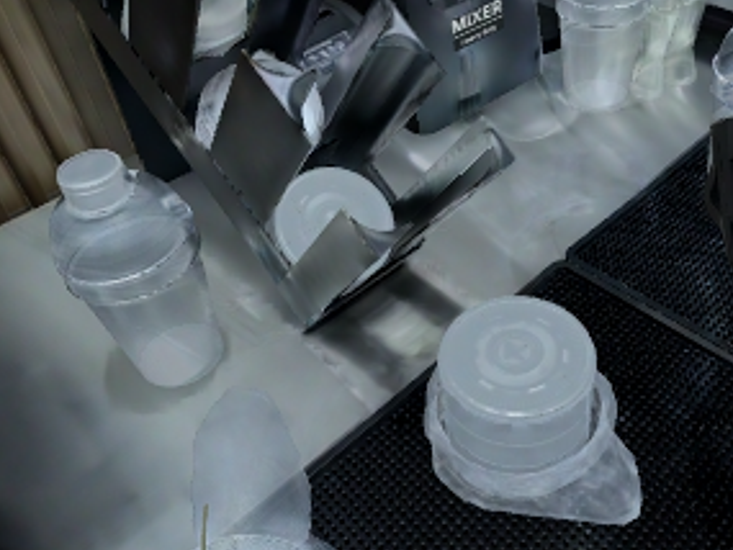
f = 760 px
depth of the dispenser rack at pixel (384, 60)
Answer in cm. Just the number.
49.5
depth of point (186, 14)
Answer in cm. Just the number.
47.9
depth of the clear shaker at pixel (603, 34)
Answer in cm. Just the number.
73.0
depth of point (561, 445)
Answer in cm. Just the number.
46.1
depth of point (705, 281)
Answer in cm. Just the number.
60.8
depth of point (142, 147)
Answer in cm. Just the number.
77.6
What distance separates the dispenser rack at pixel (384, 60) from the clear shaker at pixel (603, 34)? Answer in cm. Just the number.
34.1
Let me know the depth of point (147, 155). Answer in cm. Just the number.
78.3
